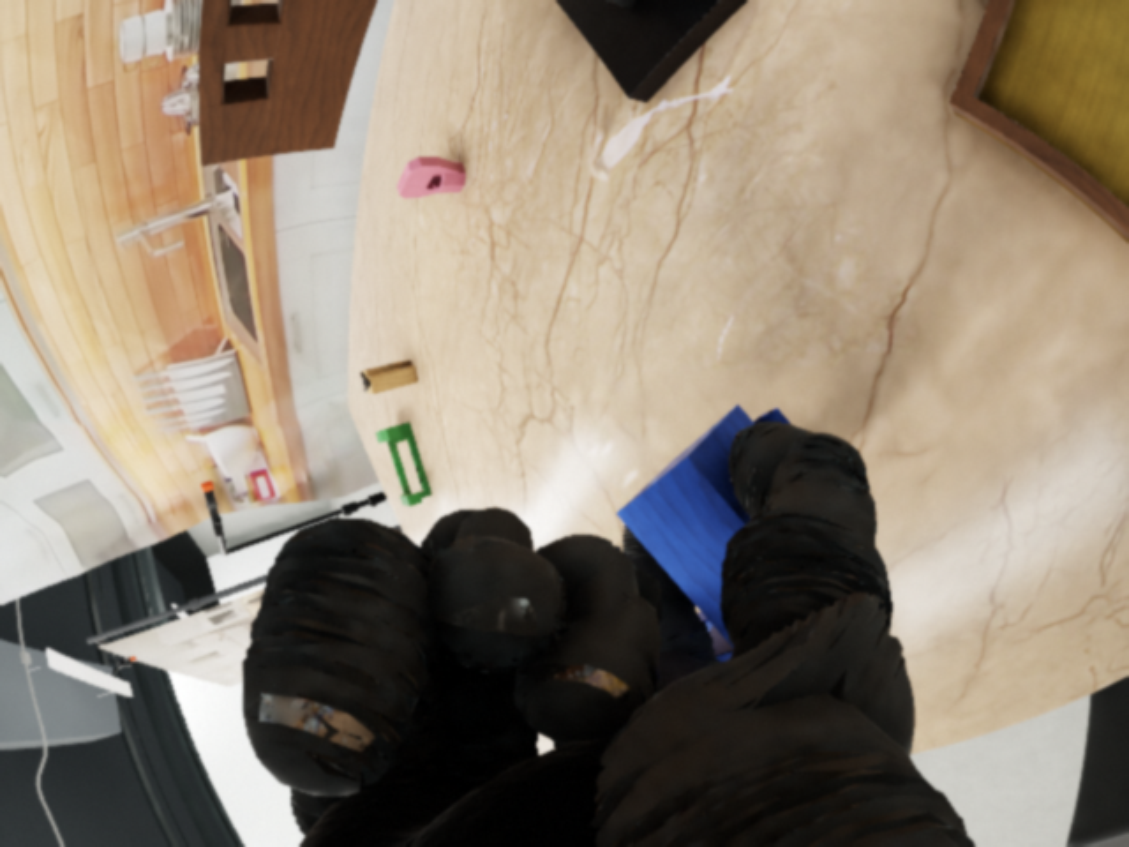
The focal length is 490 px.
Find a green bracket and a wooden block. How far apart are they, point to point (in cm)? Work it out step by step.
Green bracket: pixel (411, 500), depth: about 51.2 cm
Wooden block: pixel (385, 373), depth: about 46.2 cm
Difference across the image: about 13.5 cm
Depth difference = 51.2 - 46.2 = 5.0 cm
Straight-line distance = sqrt(difference across the image^2 + depth difference^2) = sqrt(13.5^2 + 5.0^2) = 14.4 cm
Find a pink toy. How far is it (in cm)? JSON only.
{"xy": [417, 179], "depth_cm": 29.7}
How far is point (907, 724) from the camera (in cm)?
3.3
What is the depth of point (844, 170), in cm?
13.2
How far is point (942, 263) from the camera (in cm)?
11.6
